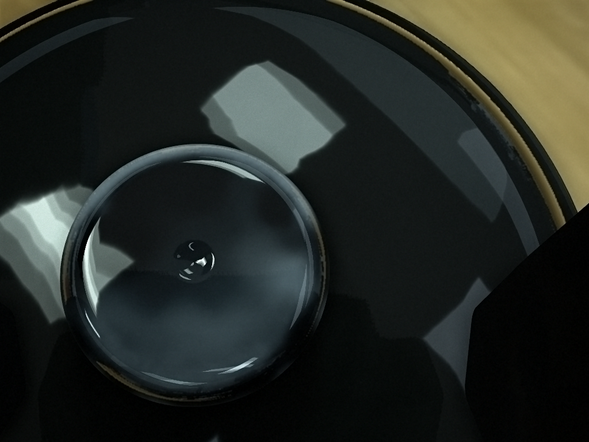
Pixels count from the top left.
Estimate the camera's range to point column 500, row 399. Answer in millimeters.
66 mm
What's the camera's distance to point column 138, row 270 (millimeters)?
74 mm
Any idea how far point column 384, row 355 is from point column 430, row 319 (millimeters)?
8 mm
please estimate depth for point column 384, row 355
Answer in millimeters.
89 mm
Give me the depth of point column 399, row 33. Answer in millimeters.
109 mm
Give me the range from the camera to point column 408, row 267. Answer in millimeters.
93 mm
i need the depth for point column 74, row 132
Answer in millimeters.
98 mm
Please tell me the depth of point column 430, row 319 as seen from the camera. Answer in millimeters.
92 mm
